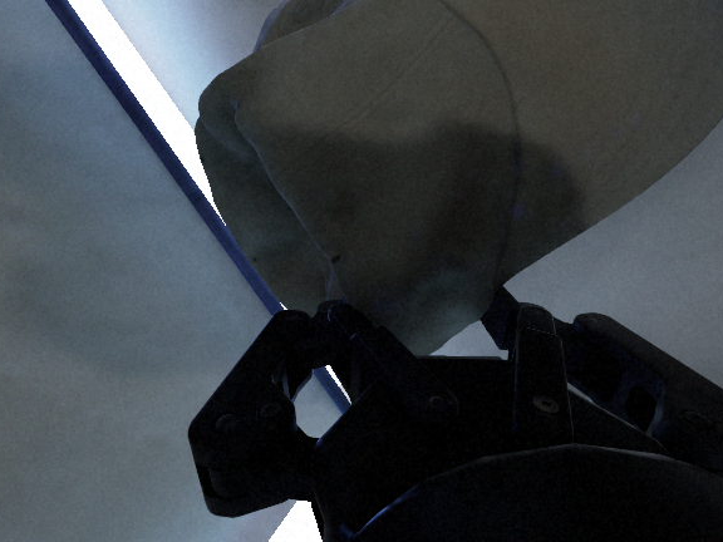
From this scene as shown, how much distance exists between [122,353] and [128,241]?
101mm

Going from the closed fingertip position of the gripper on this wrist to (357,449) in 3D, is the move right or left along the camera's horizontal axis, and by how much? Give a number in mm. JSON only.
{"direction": "left", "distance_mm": 32}

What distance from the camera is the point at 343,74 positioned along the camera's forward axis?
0.110 meters

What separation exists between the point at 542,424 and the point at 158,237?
34.8cm

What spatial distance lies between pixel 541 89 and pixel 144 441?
35.7 cm

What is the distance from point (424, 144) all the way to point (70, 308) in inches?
11.98

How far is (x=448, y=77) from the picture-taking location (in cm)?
10.5

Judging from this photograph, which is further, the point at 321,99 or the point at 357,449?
the point at 321,99

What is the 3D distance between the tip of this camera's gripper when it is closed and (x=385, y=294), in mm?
66

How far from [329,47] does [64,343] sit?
11.55 inches

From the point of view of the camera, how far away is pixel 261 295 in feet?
1.194

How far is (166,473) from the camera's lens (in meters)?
0.273

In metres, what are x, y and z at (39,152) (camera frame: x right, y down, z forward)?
(-0.270, -0.100, 0.268)

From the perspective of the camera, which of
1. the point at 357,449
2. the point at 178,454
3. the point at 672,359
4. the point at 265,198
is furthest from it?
the point at 178,454

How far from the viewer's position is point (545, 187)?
4.59 inches

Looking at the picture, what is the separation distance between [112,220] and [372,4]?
0.973ft

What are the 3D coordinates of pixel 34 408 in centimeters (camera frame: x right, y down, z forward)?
(-23.6, 9.9, 23.2)

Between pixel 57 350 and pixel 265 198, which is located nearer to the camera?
pixel 265 198

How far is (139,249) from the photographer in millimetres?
300

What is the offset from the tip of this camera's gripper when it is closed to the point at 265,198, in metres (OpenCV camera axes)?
(-0.085, -0.049, 0.005)

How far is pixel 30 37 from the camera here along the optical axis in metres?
0.287

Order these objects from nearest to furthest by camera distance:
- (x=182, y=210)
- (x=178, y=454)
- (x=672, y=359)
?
(x=672, y=359) < (x=178, y=454) < (x=182, y=210)

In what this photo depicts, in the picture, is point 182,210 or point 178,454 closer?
point 178,454

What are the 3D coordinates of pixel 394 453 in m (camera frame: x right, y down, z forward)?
(0.007, 0.040, 0.069)

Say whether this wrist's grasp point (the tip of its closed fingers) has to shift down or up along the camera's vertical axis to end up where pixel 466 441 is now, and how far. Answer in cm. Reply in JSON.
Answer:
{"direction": "down", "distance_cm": 3.1}

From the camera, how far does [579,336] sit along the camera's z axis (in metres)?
0.118

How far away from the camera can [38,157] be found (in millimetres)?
267
